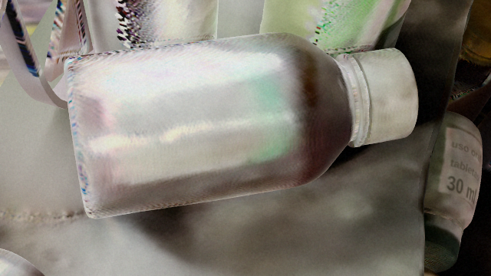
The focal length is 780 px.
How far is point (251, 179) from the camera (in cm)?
23.8
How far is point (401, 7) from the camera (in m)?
0.258
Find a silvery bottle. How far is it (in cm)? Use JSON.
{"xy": [128, 105], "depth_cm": 22.4}
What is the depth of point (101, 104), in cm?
22.3
